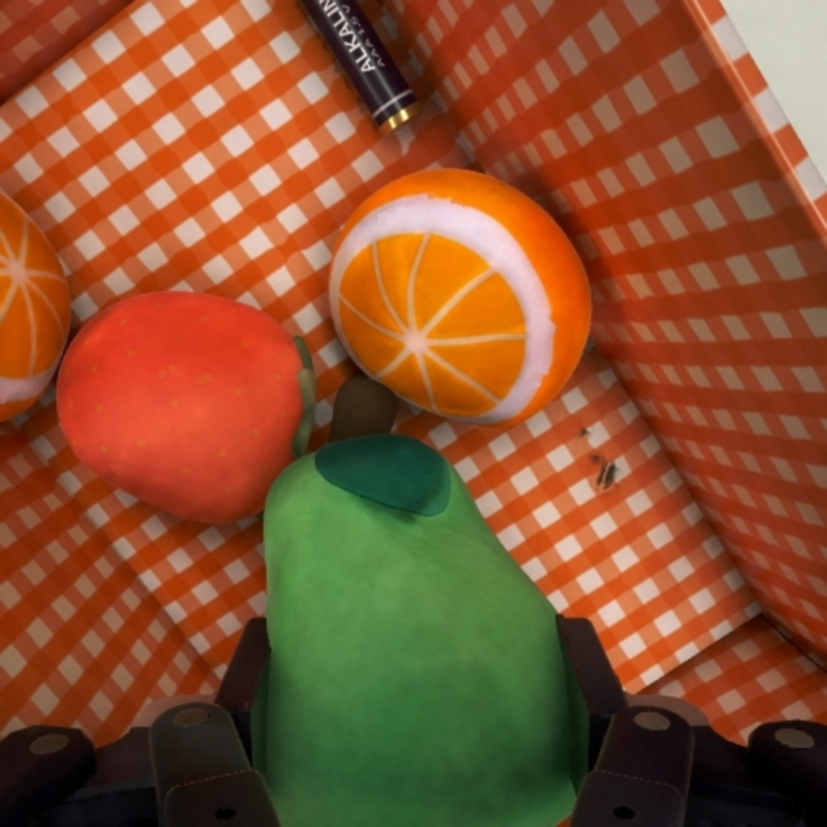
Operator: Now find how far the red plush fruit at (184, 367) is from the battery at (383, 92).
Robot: 7.6 cm
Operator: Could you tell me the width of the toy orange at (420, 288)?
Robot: 5.5 cm
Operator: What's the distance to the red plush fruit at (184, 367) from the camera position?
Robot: 16.8 cm
